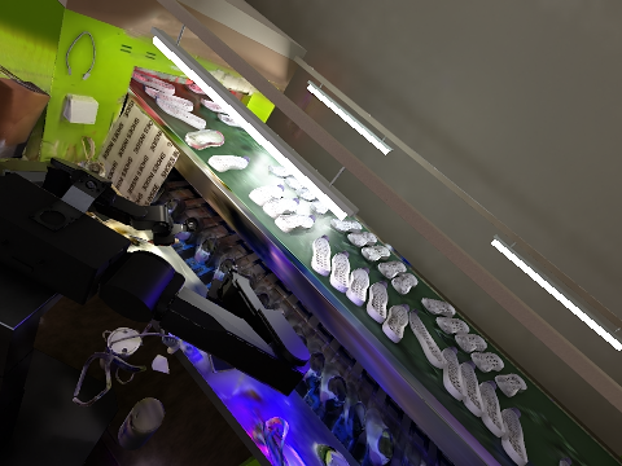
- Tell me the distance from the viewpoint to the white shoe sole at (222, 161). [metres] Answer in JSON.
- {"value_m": 1.2}
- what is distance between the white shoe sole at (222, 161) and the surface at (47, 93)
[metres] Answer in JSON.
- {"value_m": 0.6}
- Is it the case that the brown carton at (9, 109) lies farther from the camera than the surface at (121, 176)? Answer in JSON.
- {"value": false}
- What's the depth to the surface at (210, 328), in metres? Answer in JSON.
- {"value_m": 0.6}
